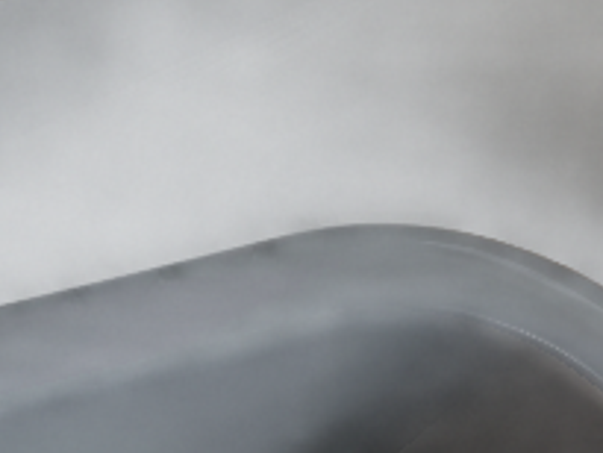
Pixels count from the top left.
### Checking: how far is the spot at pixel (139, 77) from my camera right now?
about 17.5 cm

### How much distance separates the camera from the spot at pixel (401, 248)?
about 16.0 cm

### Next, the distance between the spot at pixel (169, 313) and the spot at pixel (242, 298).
about 0.9 cm

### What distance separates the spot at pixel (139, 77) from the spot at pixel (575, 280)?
about 6.2 cm

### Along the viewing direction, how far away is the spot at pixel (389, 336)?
about 16.2 cm

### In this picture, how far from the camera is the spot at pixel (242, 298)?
about 15.5 cm

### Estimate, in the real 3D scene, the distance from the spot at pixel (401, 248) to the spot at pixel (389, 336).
about 1.1 cm

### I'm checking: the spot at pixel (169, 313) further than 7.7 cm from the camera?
yes

